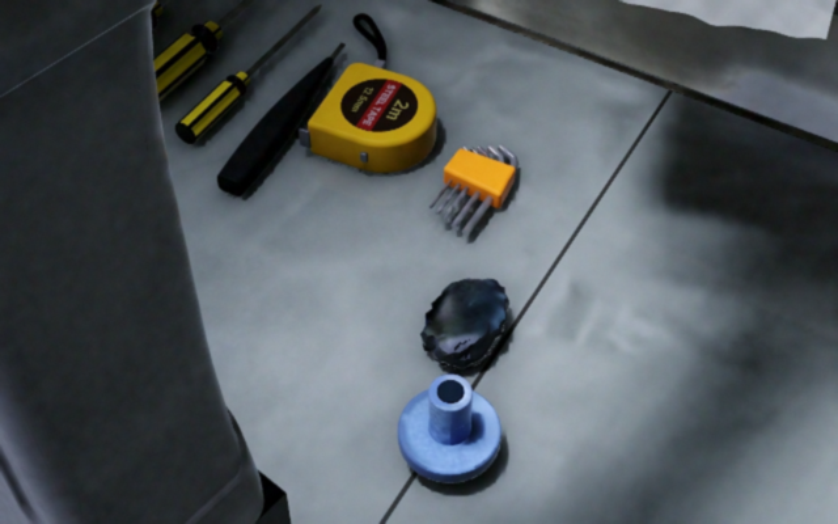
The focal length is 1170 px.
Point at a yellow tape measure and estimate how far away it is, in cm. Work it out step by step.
Location: (364, 104)
Endpoints: (336, 82), (435, 131)
Size in pixels = sqrt((435 - 336)**2 + (131 - 82)**2) = 110 px
Real size ~ 6.0 cm
Distance = focal length * real size / size in pixels = 1170 * 6.0 / 110 = 63.8 cm
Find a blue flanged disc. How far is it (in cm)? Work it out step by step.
Location: (456, 444)
Endpoints: (413, 398), (485, 470)
Size in pixels = sqrt((485 - 413)**2 + (470 - 398)**2) = 102 px
Real size ~ 4.4 cm
Distance = focal length * real size / size in pixels = 1170 * 4.4 / 102 = 50.5 cm
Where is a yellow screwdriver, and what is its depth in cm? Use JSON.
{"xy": [180, 68], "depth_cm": 64.1}
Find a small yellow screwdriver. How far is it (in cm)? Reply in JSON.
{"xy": [210, 108], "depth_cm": 62.1}
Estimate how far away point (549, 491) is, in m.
0.49
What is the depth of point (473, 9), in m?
0.69
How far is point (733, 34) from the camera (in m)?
0.61
